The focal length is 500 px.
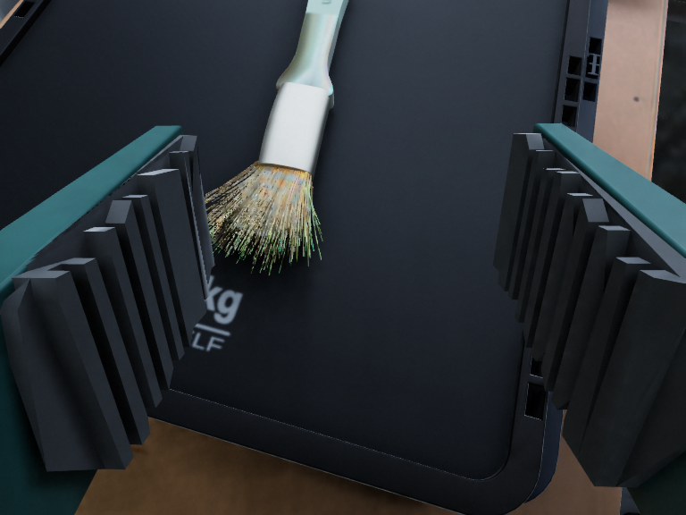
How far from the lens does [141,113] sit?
203mm

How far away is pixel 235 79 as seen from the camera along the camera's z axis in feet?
0.690

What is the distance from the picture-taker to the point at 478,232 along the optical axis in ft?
0.580

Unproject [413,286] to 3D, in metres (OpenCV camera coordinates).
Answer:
(0.024, 0.010, 0.168)

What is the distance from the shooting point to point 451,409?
0.151 meters

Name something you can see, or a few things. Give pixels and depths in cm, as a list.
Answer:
- paintbrush (294, 104): 18.6 cm

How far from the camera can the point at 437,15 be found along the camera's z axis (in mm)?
224

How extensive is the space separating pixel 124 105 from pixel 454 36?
0.473ft

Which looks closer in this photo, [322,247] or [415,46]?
[322,247]

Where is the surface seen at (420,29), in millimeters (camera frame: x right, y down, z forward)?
(34, -101, 221)

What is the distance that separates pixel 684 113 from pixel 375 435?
1.217 meters

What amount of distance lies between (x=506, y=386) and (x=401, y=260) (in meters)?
0.053

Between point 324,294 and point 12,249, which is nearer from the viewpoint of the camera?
point 12,249

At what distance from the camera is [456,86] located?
206 millimetres

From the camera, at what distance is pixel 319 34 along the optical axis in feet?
0.678

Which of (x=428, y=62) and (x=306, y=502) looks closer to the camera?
(x=428, y=62)

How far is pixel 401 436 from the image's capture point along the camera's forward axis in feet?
0.486

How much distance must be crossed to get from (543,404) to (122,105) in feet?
0.635
